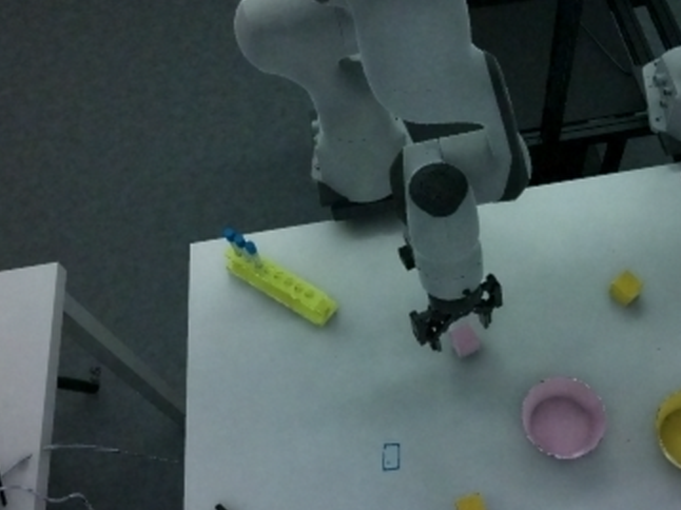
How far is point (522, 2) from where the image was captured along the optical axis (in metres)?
1.490

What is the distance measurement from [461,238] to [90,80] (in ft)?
6.965

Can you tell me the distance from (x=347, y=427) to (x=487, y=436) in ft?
0.691

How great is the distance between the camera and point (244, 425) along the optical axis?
1.104 metres

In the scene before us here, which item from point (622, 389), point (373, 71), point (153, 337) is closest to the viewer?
point (373, 71)

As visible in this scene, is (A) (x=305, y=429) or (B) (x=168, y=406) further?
(B) (x=168, y=406)

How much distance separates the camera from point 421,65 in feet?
2.139

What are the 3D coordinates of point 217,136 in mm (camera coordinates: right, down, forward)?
(-392, -386, 2413)

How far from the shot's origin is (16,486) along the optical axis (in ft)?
3.516

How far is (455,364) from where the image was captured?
109.6cm

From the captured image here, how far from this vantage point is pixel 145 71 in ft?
8.556

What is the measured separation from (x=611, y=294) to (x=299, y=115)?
1.512m

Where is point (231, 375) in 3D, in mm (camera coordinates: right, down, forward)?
(-168, 190, 1148)

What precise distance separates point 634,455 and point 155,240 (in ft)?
5.330

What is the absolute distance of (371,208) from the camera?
122.3 centimetres

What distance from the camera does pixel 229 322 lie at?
1.196m

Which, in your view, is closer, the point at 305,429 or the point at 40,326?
the point at 305,429
